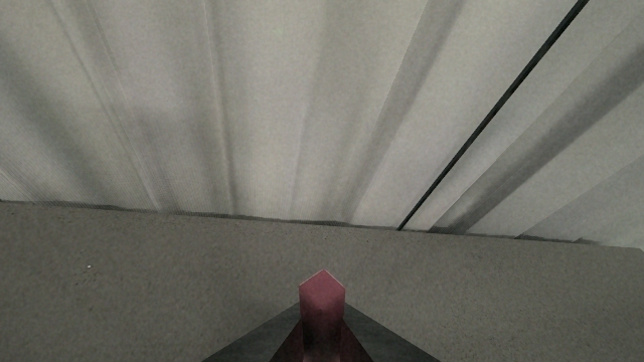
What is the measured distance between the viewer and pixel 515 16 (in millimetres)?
239

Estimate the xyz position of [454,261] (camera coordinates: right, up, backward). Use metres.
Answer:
(0.247, -0.151, -0.456)

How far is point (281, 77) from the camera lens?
0.272 m

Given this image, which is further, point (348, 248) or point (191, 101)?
point (348, 248)

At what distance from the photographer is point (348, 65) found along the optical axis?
274mm

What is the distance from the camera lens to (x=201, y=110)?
0.311 meters

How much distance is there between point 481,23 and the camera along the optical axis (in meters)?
0.243

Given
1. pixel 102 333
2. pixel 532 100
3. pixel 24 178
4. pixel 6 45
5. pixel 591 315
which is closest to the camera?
pixel 6 45

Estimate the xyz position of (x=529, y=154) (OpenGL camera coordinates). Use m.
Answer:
(0.379, 0.049, -0.446)

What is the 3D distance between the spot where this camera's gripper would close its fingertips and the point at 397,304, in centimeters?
36.6

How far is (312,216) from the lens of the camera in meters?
0.494

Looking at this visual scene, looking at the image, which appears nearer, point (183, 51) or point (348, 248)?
point (183, 51)

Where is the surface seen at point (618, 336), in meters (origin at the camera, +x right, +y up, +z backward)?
(0.523, -0.274, -0.431)

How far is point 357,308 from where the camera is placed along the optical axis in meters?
0.361

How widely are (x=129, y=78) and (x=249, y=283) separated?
0.293m

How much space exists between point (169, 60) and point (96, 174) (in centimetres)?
23.6

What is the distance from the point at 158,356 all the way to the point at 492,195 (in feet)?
2.053

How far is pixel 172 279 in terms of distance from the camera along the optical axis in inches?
13.03

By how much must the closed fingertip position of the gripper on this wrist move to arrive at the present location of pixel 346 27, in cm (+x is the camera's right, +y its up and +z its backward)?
(2.5, 19.3, -17.7)

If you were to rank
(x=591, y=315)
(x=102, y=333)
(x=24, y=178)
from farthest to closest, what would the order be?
(x=591, y=315) > (x=24, y=178) > (x=102, y=333)

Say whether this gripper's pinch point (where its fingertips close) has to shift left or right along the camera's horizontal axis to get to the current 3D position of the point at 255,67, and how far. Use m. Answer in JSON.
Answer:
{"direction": "left", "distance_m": 0.073}

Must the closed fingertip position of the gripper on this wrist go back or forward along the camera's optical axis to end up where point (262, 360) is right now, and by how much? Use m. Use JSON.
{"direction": "back", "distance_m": 0.033}

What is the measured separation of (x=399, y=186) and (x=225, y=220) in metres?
0.300

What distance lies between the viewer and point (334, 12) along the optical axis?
0.232 metres

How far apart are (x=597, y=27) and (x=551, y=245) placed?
0.482m

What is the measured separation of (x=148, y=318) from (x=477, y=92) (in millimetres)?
485

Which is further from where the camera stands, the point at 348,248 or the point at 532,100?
the point at 348,248
